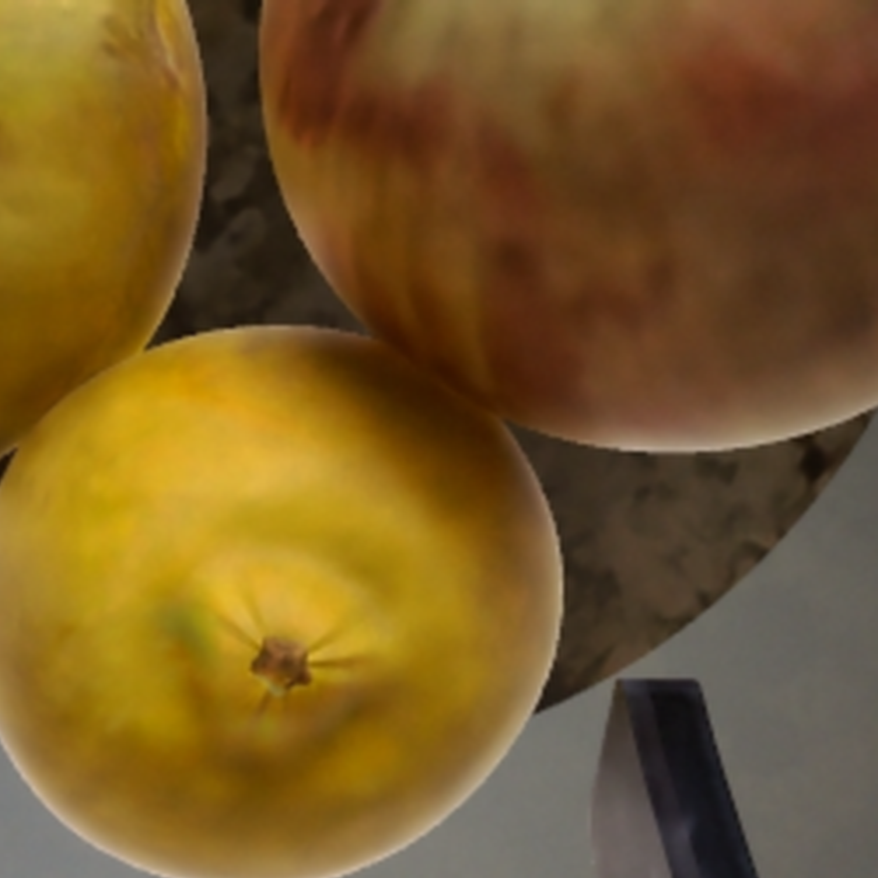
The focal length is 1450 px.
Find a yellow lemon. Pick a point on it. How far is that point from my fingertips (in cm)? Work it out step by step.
Where the fingertips would meet: at (202, 669), depth ≈ 14.5 cm
Yellow lemon: at (257, 641), depth ≈ 12.7 cm
Forward = object depth - fingertip depth = 12.7 - 14.5 = -1.8 cm
Right of the fingertips ≈ 0.6 cm
Down from the fingertips ≈ -0.5 cm
Straight-line distance = √(forward² + right² + down²) = √((-1.8)² + 0.6² + (-0.5)²) = 2.0 cm
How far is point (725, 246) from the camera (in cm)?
11.7
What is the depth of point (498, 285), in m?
0.125
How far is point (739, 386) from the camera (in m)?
0.128
